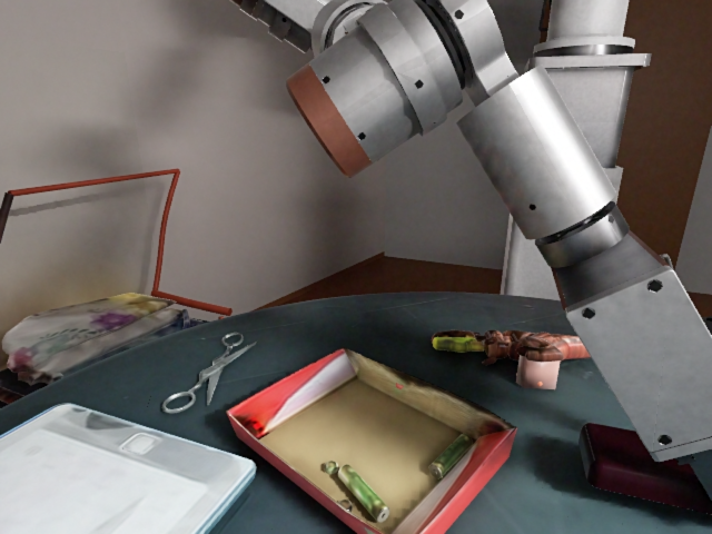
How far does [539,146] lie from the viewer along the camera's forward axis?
0.218 m

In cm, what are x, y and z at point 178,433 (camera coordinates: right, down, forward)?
(-13.9, 13.1, 34.0)

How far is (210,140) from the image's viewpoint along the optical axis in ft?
5.853

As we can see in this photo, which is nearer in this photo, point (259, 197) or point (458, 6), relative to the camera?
point (458, 6)

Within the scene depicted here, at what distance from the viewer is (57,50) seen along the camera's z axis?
1291mm

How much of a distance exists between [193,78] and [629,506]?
183.3 cm

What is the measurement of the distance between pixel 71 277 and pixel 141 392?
4.245ft

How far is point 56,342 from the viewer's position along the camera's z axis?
93.9 cm

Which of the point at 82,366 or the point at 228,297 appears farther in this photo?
the point at 228,297

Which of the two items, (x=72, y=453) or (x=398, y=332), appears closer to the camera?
(x=72, y=453)

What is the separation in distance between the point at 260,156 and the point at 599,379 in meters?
1.855

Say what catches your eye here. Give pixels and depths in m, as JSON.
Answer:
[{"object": "flowered cloth", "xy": [29, 347], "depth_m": 0.917}, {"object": "silver scissors", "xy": [223, 358], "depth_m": 0.441}, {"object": "chair", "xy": [220, 309], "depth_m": 1.296}, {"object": "green battery", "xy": [456, 447], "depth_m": 0.308}]

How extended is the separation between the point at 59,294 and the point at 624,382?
1.644 m

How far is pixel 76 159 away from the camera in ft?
4.548

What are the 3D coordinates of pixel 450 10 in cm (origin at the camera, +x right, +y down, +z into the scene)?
(4.5, -12.3, 20.7)

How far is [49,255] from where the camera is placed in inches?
54.08

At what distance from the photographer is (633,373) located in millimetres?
188

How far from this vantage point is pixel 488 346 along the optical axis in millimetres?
436
